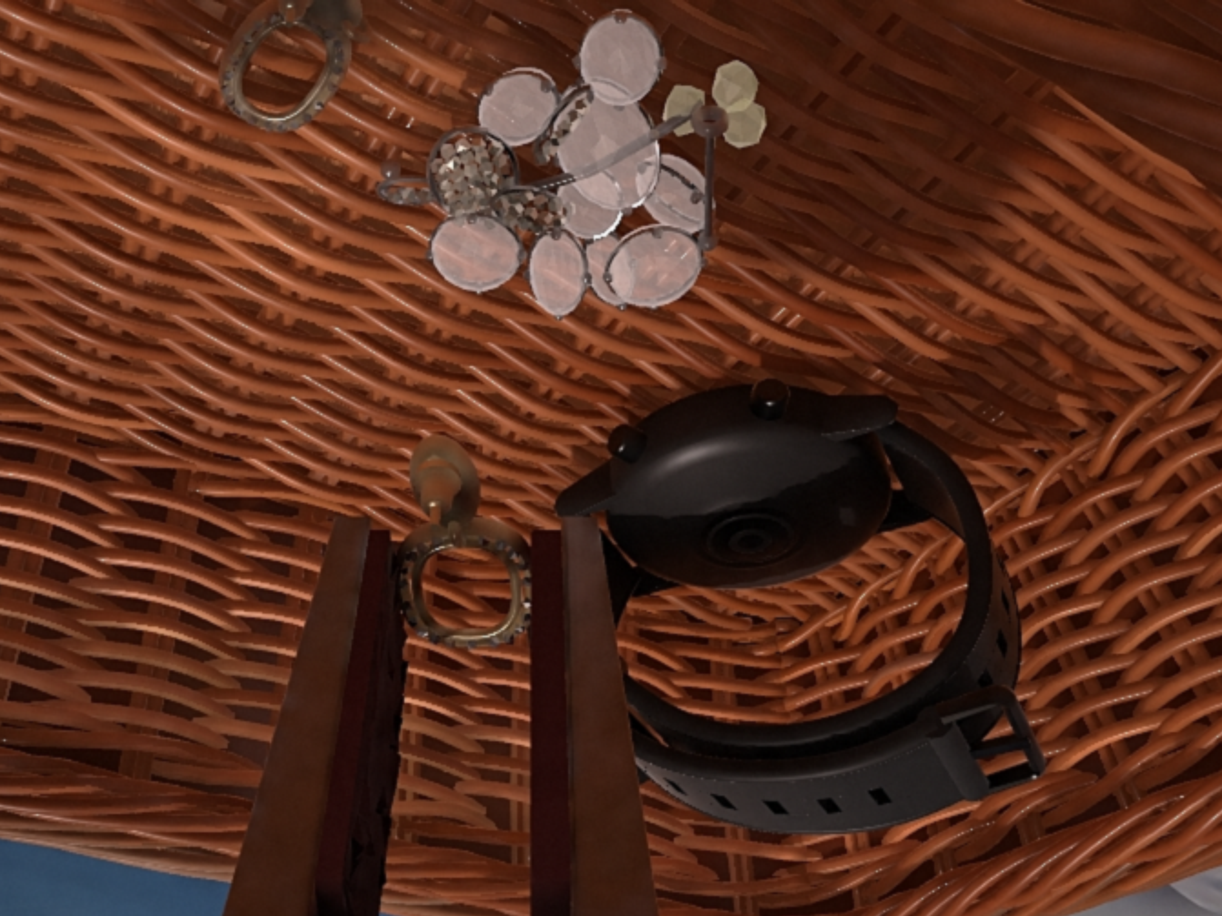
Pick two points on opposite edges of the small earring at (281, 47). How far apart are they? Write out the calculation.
Physical span ≈ 1.2 cm
Edge pixels: (242, 22), (340, 85)
Span in the image = sqrt((340 - 242)^2 + (85 - 22)^2) = 117 px
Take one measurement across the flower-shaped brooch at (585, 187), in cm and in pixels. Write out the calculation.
Physical span ≈ 4.3 cm
Edge pixels: (455, 285), (748, 66)
Span in the image = sqrt((748 - 455)^2 + (285 - 66)^2) = 366 px
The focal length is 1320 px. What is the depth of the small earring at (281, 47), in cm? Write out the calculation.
Distance = focal length * physical span / span in the image = 1320 * 1.2 / 117 = 13.5 cm
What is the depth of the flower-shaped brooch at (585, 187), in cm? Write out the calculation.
Distance = focal length * physical span / span in the image = 1320 * 4.3 / 366 = 15.5 cm
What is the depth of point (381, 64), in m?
0.159
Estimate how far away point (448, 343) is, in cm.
19.6
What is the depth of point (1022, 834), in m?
0.224
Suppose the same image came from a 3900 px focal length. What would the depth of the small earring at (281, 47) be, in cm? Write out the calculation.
Distance = focal length * physical span / span in the image = 3900 * 1.2 / 117 = 40.0 cm
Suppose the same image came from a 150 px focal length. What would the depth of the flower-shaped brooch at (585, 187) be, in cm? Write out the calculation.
Distance = focal length * physical span / span in the image = 150 * 4.3 / 366 = 1.8 cm
